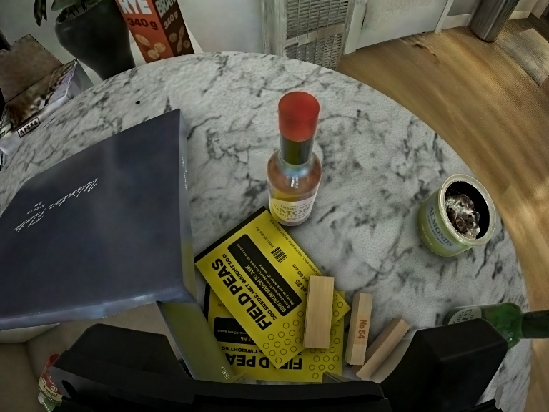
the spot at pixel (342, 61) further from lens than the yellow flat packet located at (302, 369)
yes
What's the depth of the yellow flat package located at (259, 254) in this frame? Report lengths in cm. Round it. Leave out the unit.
30
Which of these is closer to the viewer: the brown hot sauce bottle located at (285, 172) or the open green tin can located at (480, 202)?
brown hot sauce bottle
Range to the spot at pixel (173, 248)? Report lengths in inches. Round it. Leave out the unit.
7
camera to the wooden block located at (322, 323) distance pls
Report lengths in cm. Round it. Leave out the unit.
26
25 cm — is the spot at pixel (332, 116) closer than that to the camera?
no
